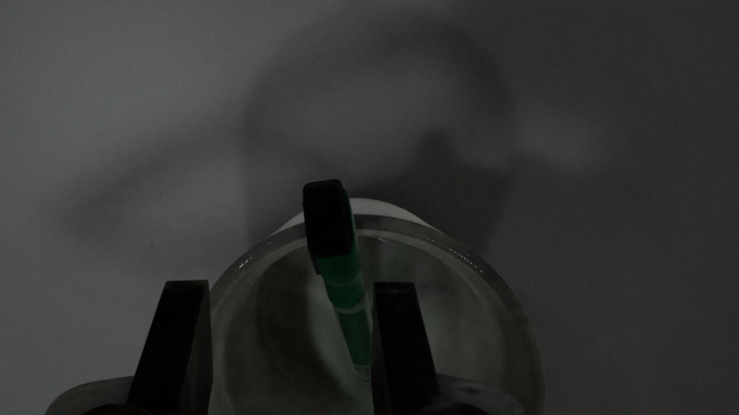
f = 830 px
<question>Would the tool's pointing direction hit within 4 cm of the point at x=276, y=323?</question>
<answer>no</answer>
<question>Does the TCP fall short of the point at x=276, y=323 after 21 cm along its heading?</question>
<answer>no</answer>
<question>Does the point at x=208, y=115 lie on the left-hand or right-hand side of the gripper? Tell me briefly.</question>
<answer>Left, that's it.</answer>
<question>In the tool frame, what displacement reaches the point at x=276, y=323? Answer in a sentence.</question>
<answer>The gripper should go 0.8 cm left, 7.8 cm down and 12.6 cm forward.</answer>
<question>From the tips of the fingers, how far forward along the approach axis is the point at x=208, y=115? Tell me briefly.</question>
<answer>15.5 cm in the pointing direction.</answer>
